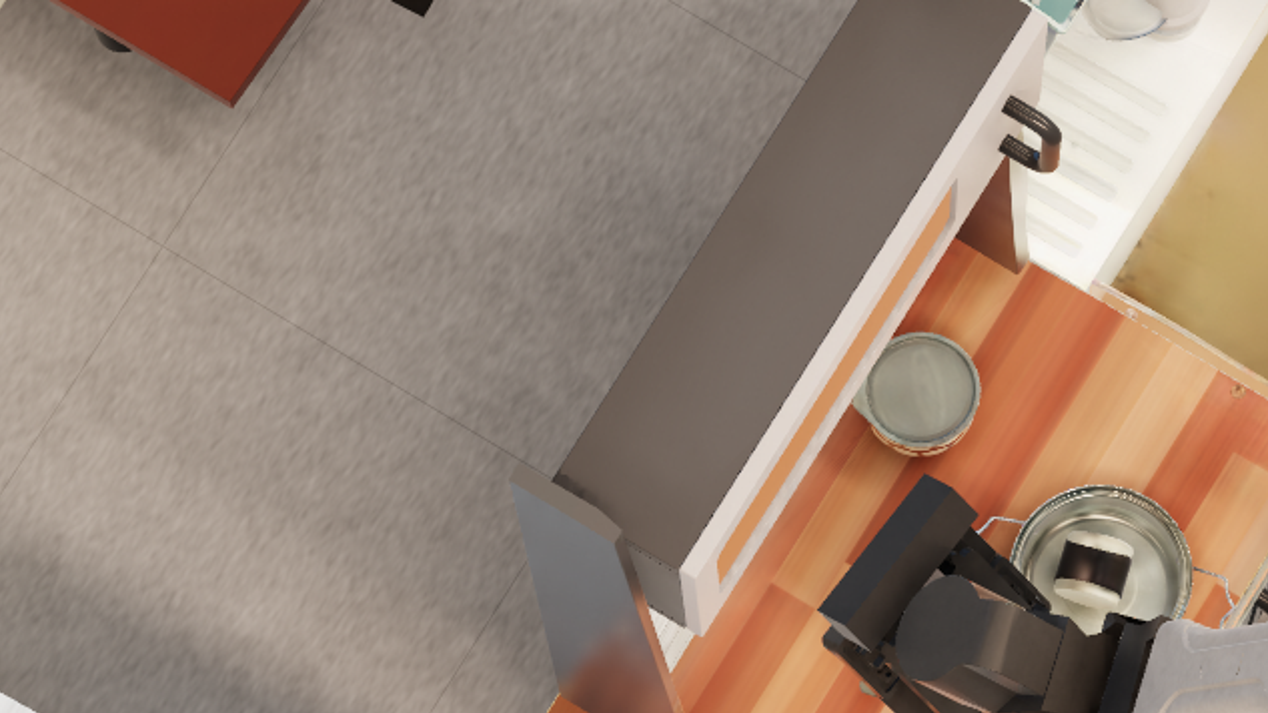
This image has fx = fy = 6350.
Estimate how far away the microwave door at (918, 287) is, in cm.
305.6
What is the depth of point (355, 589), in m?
3.975
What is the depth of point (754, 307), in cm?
296.9
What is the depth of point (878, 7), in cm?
300.0
